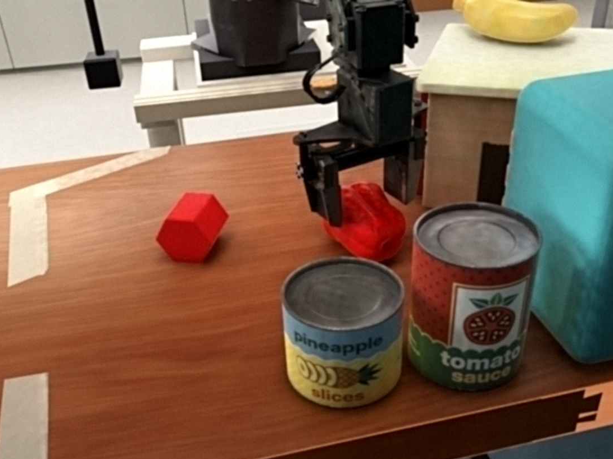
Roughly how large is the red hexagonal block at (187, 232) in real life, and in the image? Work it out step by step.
Real size ≈ 5.7 cm
Opposite edges: (171, 260), (211, 193)
Size in the image = √((211 − 171)² + (260 − 193)²) = 78 px
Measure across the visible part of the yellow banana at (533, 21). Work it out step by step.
Real size ≈ 8.4 cm
Opposite edges: (463, 16), (572, 25)
Size in the image = √((572 − 463)² + (25 − 16)²) = 109 px
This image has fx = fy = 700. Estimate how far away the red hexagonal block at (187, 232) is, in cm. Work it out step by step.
Distance = focal length × real size / size in the image = 700 × 5.7 / 78 = 51.2 cm
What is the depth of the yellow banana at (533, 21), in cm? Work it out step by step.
Distance = focal length × real size / size in the image = 700 × 8.4 / 109 = 53.9 cm
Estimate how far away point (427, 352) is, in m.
0.387
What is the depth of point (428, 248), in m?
0.364
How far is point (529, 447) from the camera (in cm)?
73.3
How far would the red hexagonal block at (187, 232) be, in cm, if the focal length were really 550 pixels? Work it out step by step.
Distance = focal length × real size / size in the image = 550 × 5.7 / 78 = 40.2 cm
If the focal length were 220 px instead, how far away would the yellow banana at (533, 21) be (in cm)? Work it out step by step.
Distance = focal length × real size / size in the image = 220 × 8.4 / 109 = 17.0 cm
